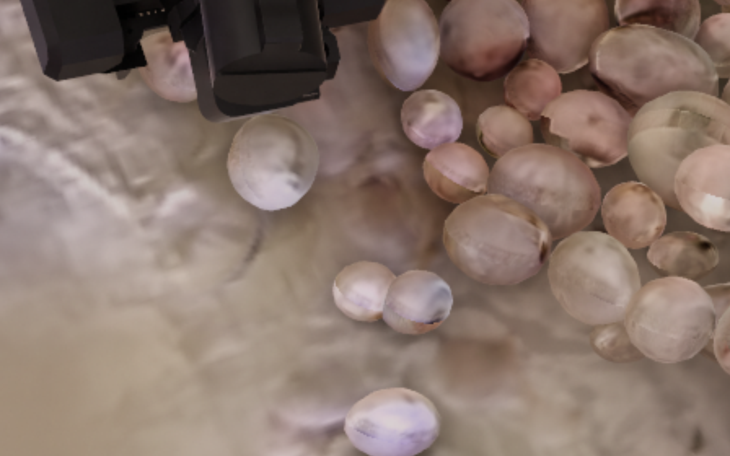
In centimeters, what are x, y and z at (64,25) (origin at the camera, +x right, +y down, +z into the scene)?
(-15.2, -10.3, 249.9)

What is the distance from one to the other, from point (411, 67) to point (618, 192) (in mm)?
129

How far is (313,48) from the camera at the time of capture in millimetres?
2403

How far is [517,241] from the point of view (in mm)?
2586

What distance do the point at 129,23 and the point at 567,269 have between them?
267mm

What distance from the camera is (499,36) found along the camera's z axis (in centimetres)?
263.7

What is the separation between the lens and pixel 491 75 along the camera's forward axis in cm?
265.2

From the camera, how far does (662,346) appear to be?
8.392 ft

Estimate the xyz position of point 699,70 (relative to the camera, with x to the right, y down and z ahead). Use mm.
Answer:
(179, -84, 2649)

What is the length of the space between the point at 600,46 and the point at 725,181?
0.12 metres

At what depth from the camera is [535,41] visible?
2.66 metres

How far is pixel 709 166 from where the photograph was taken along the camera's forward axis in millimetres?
2563

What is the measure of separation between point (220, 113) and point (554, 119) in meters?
0.22

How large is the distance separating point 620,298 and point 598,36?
156 millimetres

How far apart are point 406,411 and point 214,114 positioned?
0.19 metres

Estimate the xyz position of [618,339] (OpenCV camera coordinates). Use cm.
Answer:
(13.3, 5.9, 259.0)

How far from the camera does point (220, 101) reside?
2.48 metres

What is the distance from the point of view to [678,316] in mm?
2555
